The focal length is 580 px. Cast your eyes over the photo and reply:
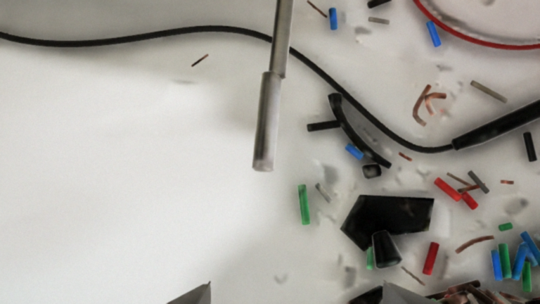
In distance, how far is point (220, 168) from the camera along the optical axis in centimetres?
28.5

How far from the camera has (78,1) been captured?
0.30 metres

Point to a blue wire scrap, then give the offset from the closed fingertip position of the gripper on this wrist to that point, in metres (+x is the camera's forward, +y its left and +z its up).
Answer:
(526, 249), offset (0.126, -0.117, -0.011)

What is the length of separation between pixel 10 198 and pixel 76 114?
5.0 cm

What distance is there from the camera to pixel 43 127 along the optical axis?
283mm

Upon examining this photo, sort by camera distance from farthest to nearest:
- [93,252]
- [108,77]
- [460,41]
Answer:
[460,41] > [108,77] > [93,252]

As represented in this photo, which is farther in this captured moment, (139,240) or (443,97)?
(443,97)

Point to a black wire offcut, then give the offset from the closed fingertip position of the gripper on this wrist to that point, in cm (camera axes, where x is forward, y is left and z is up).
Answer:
(376, 157), offset (13.3, -4.6, 3.3)

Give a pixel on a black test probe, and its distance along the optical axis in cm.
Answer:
(465, 141), 29.1 cm

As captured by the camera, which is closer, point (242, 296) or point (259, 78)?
point (242, 296)

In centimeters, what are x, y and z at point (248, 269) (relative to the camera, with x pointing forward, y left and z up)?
(27.5, 1.0, -5.5)

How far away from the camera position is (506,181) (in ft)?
0.97

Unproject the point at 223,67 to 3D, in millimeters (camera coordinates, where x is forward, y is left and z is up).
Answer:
(298, 24, 43)

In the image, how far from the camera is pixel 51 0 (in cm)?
29.9

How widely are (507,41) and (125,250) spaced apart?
0.747ft

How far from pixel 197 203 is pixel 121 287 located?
0.170 feet

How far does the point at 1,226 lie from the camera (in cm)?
27.0

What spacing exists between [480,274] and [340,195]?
0.257 ft

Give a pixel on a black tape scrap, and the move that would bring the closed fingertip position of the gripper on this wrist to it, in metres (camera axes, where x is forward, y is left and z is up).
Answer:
[395, 214], offset (0.127, -0.054, 0.006)

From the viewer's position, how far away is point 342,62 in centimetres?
30.5

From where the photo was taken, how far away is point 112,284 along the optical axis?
0.27 m
